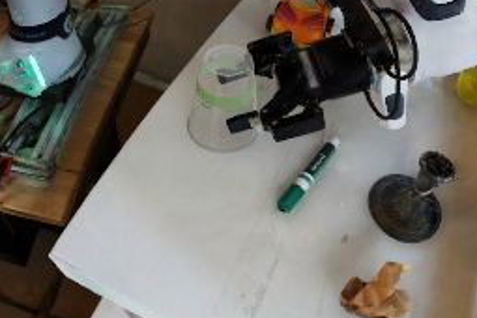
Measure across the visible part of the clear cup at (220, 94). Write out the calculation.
Physical size ≈ 12.7 cm
Edges: (219, 45), (223, 152)
Apparent size = √((223 - 219)² + (152 - 45)²) = 107 px
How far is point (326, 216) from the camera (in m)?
0.475
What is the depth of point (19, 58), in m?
0.677
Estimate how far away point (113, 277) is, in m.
0.395
